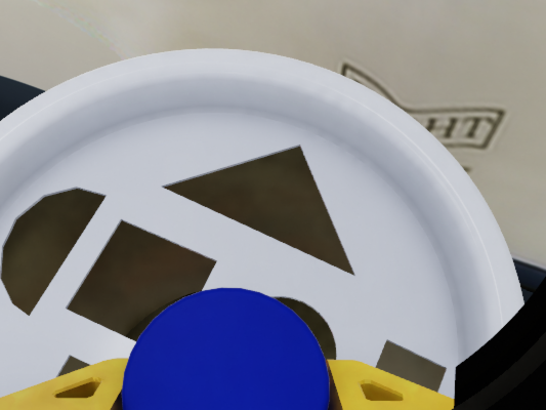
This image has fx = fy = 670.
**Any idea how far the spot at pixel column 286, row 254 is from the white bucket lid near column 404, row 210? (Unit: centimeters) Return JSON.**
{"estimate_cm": 4.1}

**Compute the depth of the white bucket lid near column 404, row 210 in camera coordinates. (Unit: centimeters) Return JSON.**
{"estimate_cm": 21.4}

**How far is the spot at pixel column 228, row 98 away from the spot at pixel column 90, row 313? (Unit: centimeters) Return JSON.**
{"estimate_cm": 16.3}

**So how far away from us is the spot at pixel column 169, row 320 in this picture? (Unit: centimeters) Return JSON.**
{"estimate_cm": 9.5}

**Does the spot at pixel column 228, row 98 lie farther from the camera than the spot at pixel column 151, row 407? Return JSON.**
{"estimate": true}

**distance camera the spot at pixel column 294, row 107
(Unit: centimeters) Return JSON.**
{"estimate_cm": 22.3}

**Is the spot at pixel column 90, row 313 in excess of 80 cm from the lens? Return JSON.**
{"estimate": false}

